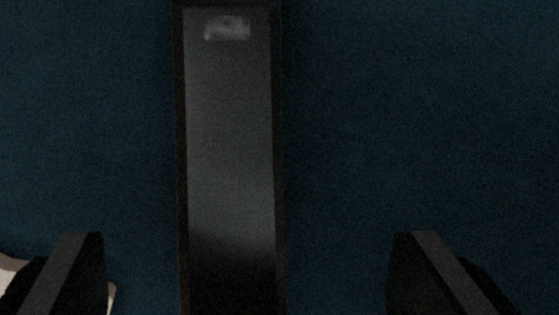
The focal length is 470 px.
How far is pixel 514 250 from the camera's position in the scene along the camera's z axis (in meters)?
0.193

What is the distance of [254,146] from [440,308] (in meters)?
0.053

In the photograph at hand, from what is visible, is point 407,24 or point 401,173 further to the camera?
point 401,173

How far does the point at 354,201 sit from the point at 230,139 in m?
0.076

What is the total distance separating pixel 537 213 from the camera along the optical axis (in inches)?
7.38

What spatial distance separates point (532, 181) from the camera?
18.1 cm

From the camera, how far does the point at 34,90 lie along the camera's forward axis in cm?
14.2

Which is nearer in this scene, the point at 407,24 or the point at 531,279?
the point at 407,24

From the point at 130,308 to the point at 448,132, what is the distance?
0.448ft

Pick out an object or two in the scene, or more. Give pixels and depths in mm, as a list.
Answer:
- black stapler (224, 240): 115 mm

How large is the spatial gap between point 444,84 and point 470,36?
1.6 cm

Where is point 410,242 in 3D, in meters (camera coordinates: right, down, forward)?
(0.025, 0.016, 0.095)

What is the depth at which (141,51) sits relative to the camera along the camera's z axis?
142mm

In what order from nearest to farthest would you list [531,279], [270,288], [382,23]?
[270,288] → [382,23] → [531,279]

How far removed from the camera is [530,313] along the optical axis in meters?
0.208

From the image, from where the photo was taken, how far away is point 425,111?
6.45 inches

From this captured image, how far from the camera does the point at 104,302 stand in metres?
0.098

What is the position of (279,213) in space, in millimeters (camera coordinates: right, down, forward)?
(-1, 14, 117)
